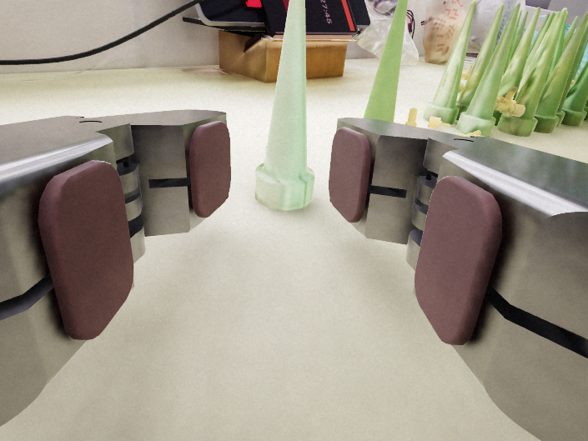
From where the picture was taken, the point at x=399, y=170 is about 10.4 cm away.
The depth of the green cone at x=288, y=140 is 15.8 cm.
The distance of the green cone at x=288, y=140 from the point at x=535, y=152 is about 10.0 cm.
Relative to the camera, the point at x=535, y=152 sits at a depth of 7.8 cm.
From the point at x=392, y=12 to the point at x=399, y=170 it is 60.4 cm.
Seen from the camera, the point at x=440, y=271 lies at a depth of 6.8 cm.
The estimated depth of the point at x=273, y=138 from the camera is 16.0 cm.
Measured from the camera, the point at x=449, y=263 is 6.5 cm away.
